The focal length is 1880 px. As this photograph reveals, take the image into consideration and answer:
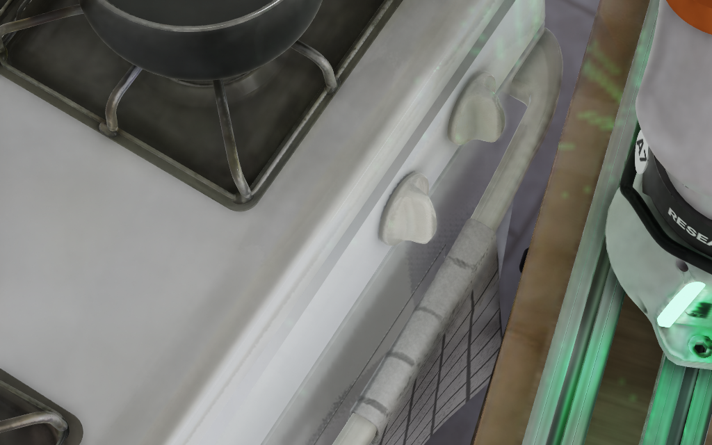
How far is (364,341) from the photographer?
1.422 m

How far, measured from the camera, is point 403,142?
1273 mm

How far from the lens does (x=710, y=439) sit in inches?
50.56

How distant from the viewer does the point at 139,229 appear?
4.035 feet

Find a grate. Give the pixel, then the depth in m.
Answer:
(124, 83), 1.232 m

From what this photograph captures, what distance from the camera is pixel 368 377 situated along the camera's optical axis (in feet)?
4.964

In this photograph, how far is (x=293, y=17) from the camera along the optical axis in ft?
3.922

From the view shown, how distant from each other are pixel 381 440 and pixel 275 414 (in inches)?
4.53

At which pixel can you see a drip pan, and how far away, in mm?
[13, 382], 1187 mm

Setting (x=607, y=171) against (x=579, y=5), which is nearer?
(x=607, y=171)

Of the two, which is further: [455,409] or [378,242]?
[455,409]

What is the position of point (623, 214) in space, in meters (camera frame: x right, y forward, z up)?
(0.178, 1.255, 0.005)

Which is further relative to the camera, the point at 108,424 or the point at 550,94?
the point at 550,94

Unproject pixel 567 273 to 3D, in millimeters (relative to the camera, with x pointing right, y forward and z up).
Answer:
(150, 1333, -36)

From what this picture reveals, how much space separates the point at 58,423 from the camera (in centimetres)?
115.7

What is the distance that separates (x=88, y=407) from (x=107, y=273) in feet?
0.298

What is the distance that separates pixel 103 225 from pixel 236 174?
9.6 centimetres

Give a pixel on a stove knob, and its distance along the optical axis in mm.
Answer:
[411,221], 1298 mm

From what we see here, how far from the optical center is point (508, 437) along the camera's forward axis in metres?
1.286

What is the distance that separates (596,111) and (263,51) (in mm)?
300
